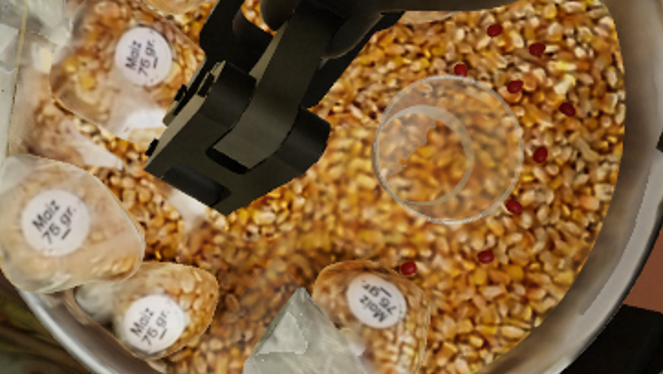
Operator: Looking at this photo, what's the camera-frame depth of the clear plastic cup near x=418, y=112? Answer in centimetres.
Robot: 45.4
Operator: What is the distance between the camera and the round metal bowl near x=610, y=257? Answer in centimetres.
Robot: 42.6
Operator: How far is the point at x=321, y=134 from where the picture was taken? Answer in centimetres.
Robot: 14.4
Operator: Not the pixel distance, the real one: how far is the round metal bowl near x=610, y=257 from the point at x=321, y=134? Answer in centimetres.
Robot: 32.2
